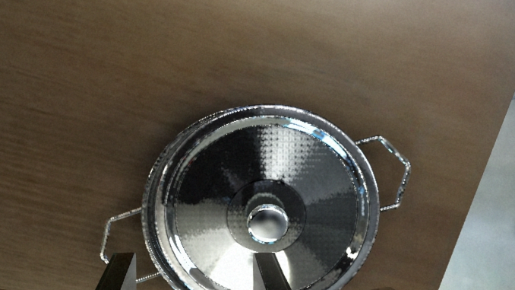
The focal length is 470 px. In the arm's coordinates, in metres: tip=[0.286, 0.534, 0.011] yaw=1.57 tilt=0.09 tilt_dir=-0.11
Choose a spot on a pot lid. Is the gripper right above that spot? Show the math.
Pot lid: at (292, 199)
Where the gripper would land: (196, 223)
Gap right in the image ≈ 0.042 m
Gap up in the image ≈ 0.012 m
Image right, in the arm's axes = (cos(yaw), sin(yaw)) = (cos(1.57), sin(1.57)) = (0.001, 1.000)
Image up, in the arm's axes = (-sin(yaw), cos(yaw)) = (-1.000, 0.001)
Move = gap right * image right + gap up * image up = 0.042 * (0.001, 1.000) + 0.012 * (-1.000, 0.001) = (-0.012, 0.042) m
Goal = tip + move = (0.286, 0.534) + (-0.012, 0.042) = (0.274, 0.576) m
Length of the move = sqrt((-0.012)^2 + 0.042^2) = 0.044 m
Lined up (within 0.02 m)? 0.044 >= 0.02, so no
